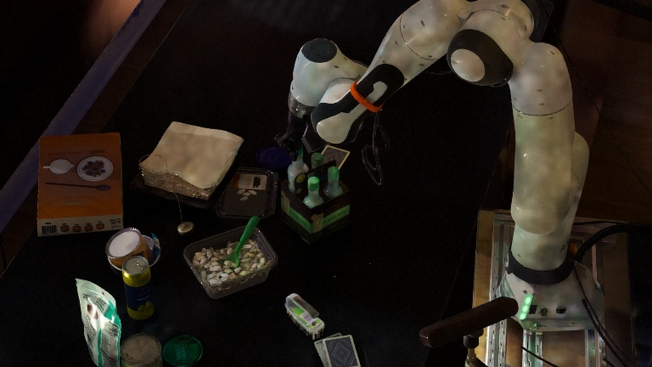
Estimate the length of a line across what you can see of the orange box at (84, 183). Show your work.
Physical span ~ 19.1 cm
Edge pixels: (38, 185), (122, 183)
Span in pixels = sqrt((122 - 38)**2 + (185 - 183)**2) = 84 px
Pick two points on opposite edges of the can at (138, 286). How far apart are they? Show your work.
Physical span ~ 5.7 cm
Edge pixels: (124, 289), (151, 285)
Span in pixels = sqrt((151 - 124)**2 + (289 - 285)**2) = 27 px
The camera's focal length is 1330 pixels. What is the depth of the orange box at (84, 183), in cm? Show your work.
Distance = focal length * physical span / span in pixels = 1330 * 19.1 / 84 = 302.4 cm
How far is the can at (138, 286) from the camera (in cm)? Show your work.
Distance = focal length * physical span / span in pixels = 1330 * 5.7 / 27 = 280.8 cm
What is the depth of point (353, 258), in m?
2.988
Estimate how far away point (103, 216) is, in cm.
301.0
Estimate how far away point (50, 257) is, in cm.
297.9
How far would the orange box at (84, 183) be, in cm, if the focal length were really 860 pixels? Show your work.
Distance = focal length * physical span / span in pixels = 860 * 19.1 / 84 = 195.5 cm
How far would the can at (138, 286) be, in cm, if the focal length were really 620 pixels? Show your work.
Distance = focal length * physical span / span in pixels = 620 * 5.7 / 27 = 130.9 cm
